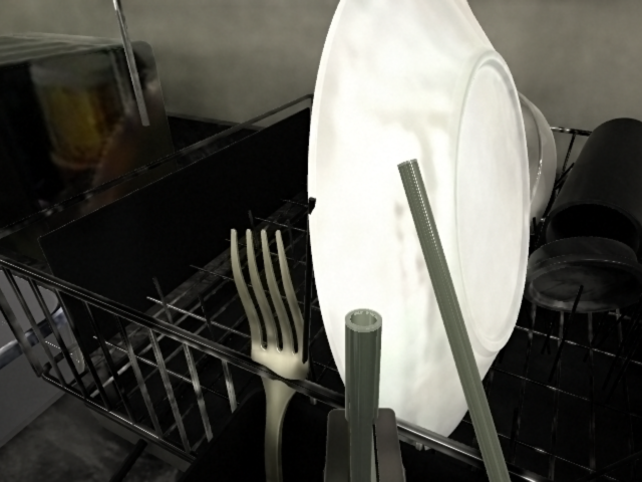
Question: Which of these is closer to the viewer: the fork at x=288, y=367 or the straw at x=433, y=258?
Answer: For the fork at x=288, y=367 versus the straw at x=433, y=258, closer to the camera is the straw.

Question: Which of these is closer to the viewer: the spot at x=472, y=156 or the spot at x=398, y=200?
Answer: For the spot at x=472, y=156 versus the spot at x=398, y=200, closer to the camera is the spot at x=398, y=200.

Question: Which of these is closer to the viewer: the spot at x=372, y=228 or the spot at x=475, y=80?
Answer: For the spot at x=372, y=228 versus the spot at x=475, y=80, closer to the camera is the spot at x=372, y=228.

